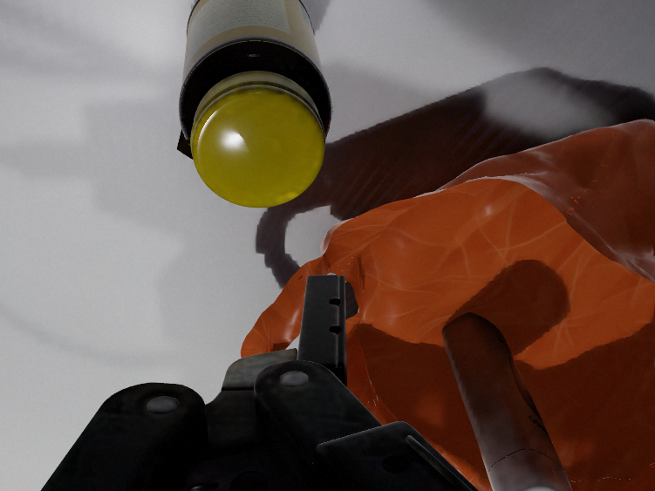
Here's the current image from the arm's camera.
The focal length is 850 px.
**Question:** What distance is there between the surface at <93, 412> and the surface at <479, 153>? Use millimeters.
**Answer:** 237

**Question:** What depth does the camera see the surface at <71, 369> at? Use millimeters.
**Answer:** 428

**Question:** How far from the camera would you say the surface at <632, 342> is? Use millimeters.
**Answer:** 456

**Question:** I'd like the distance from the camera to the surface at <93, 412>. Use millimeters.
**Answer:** 445

